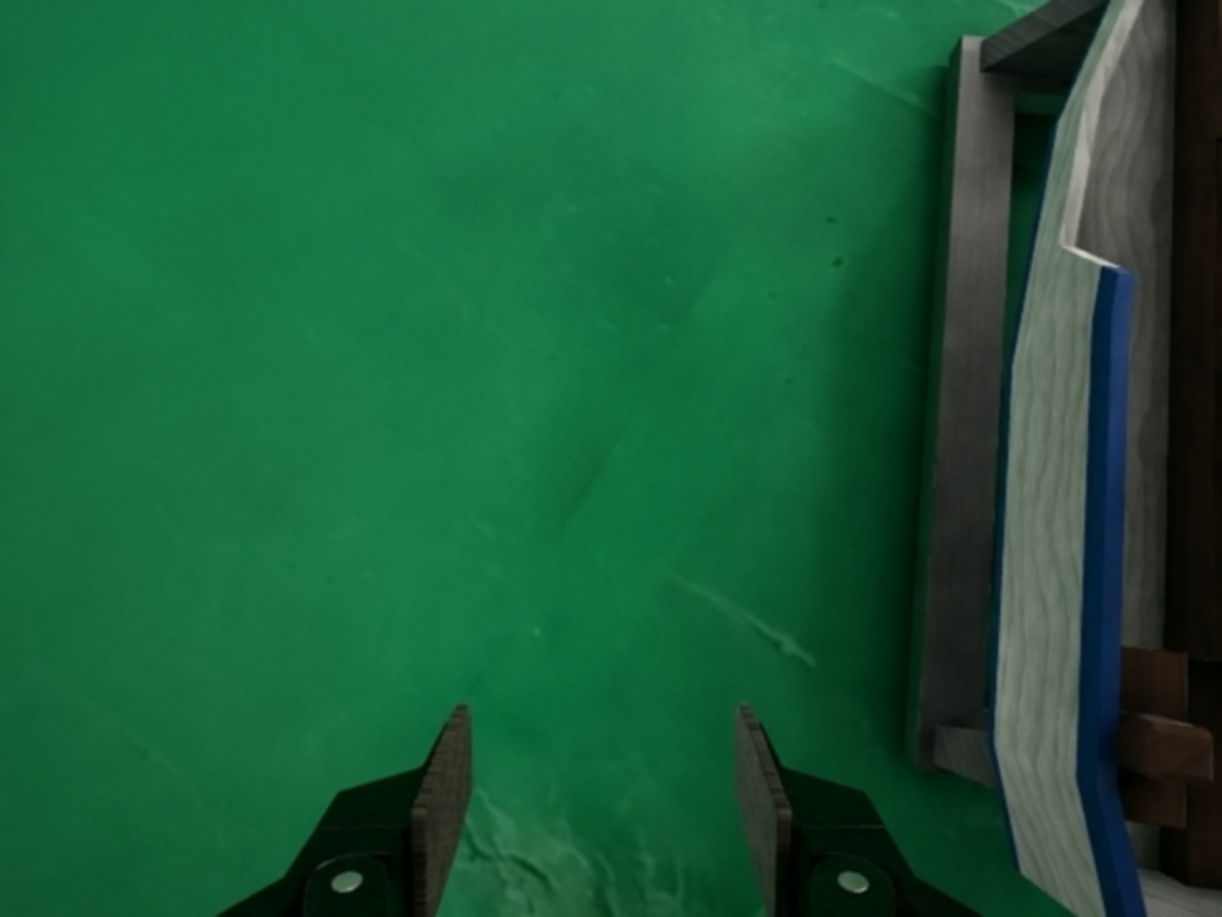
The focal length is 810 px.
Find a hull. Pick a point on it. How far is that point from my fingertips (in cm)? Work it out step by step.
Where the fingertips would meet: at (603, 741), depth ≈ 16.1 cm
Hull: at (1085, 570), depth ≈ 16.7 cm
Ahead = object depth − fingertip depth = 16.7 − 16.1 = 0.6 cm
Right of the fingertips ≈ 9.9 cm
Down from the fingertips ≈ -3.3 cm
Straight-line distance = √(ahead² + right² + down²) = √(0.6² + 9.9² + (-3.3)²) = 10.5 cm
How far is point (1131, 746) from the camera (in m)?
0.15
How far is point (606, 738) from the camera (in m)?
0.27
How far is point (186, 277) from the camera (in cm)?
29.6
